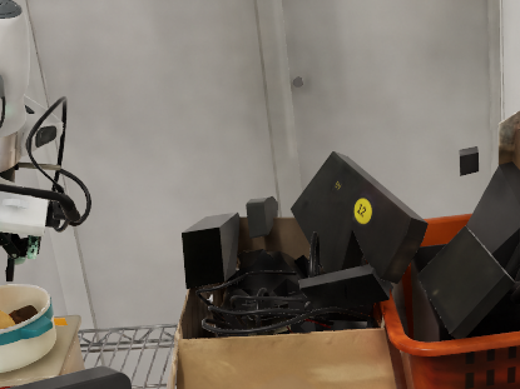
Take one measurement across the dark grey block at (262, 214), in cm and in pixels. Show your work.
Physical size ≈ 4.6 cm
Edges: (260, 197), (265, 235)
Size in pixels = √((265 − 260)² + (235 − 197)²) = 38 px
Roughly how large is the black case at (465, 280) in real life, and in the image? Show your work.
Physical size ≈ 7.8 cm
Edges: (436, 310), (491, 255)
Size in pixels = √((491 − 436)² + (310 − 255)²) = 78 px
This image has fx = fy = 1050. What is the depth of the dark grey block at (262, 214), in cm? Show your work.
Depth = focal length × physical size / size in pixels = 1050 × 4.6 / 38 = 127.1 cm
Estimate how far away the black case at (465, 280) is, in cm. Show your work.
Depth = focal length × physical size / size in pixels = 1050 × 7.8 / 78 = 105.0 cm
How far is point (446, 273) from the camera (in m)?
1.059
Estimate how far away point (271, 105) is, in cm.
194.4
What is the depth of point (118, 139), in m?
1.971
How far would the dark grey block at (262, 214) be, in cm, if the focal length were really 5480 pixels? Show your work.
Depth = focal length × physical size / size in pixels = 5480 × 4.6 / 38 = 663.4 cm
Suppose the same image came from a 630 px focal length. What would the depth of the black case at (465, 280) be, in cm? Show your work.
Depth = focal length × physical size / size in pixels = 630 × 7.8 / 78 = 63.0 cm
